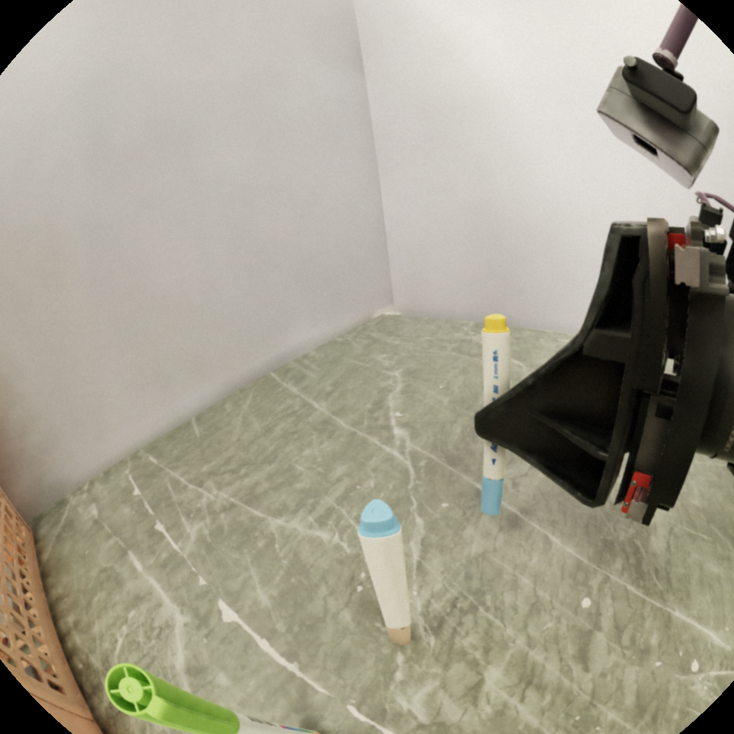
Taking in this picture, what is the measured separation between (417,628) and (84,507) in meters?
0.361

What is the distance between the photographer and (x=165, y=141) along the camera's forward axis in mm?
301

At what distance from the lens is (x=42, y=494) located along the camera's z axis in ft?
0.771

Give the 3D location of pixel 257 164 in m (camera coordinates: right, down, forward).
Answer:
(-0.174, -0.317, 0.429)

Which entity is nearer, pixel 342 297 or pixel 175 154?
pixel 175 154

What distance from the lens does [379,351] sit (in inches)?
21.28

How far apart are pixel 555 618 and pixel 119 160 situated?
588mm

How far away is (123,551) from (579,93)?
2.979ft

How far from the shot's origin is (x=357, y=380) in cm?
45.4

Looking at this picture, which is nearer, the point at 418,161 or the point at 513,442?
the point at 513,442

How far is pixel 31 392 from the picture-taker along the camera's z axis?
9.04 inches

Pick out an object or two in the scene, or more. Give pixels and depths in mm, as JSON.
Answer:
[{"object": "white pen", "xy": [496, 366], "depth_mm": 146}, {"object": "blue pen cap", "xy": [495, 496], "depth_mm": 173}]

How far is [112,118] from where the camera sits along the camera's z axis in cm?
23.1

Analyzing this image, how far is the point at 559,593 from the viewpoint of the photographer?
0.144 metres

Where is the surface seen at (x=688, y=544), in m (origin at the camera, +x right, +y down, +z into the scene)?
(0.234, 0.131, 0.129)

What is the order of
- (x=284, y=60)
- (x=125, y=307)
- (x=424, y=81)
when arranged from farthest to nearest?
(x=424, y=81), (x=284, y=60), (x=125, y=307)

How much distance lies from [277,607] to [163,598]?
0.092 meters

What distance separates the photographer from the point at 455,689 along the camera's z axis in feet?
0.351
